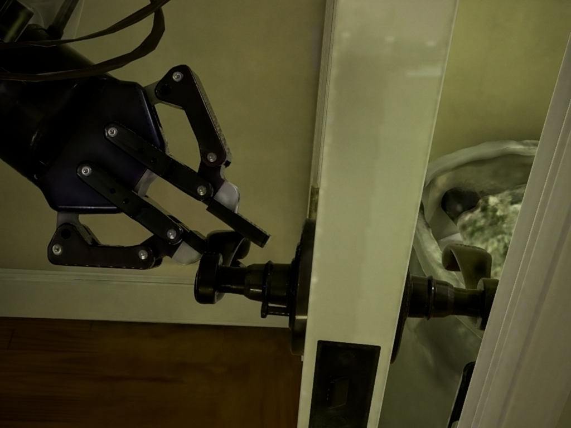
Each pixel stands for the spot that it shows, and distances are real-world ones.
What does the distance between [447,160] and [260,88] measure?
29.8cm

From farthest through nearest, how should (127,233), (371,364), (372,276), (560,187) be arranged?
1. (127,233)
2. (371,364)
3. (372,276)
4. (560,187)

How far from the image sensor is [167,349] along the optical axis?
1.572 m

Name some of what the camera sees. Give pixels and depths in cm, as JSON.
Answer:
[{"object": "white door", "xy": [352, 300], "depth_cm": 32.7}]

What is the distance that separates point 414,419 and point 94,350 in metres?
0.619

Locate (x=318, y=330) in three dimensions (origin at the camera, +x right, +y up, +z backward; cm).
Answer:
(1.3, -4.6, -33.9)

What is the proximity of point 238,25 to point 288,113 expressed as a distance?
164 mm

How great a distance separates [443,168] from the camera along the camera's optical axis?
1251 millimetres

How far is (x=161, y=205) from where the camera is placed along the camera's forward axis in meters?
1.442

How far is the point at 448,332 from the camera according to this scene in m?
1.106

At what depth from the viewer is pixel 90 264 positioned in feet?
1.542

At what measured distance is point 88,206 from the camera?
0.474 meters

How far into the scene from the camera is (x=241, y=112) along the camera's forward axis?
4.349 feet

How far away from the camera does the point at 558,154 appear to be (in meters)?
0.220

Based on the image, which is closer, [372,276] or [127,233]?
[372,276]

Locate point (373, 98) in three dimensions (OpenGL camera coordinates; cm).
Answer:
(2.7, 3.6, -27.0)

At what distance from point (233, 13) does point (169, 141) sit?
24.7cm

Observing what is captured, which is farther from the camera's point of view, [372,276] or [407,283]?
[407,283]
